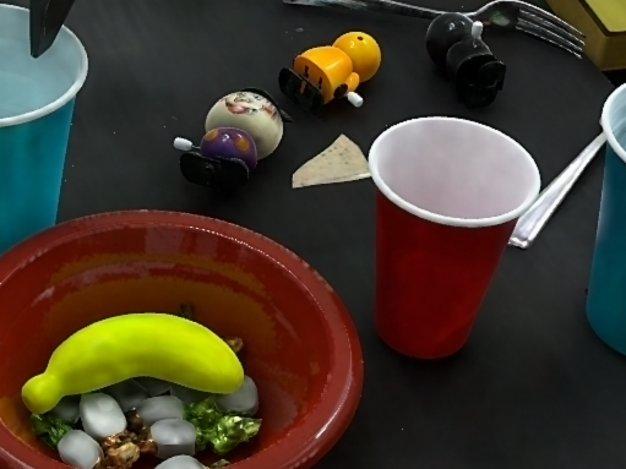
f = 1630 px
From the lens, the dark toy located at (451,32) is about 94.5 centimetres away.
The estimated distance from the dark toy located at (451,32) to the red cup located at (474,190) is 20.0 centimetres.
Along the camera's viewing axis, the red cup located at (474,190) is 77.0 centimetres out.
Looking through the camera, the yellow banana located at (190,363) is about 71.0 centimetres away.
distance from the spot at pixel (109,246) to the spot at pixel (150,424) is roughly 8.9 centimetres
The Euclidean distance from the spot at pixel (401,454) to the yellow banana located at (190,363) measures 10.3 centimetres.
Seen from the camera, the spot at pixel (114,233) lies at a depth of 74.8 centimetres.
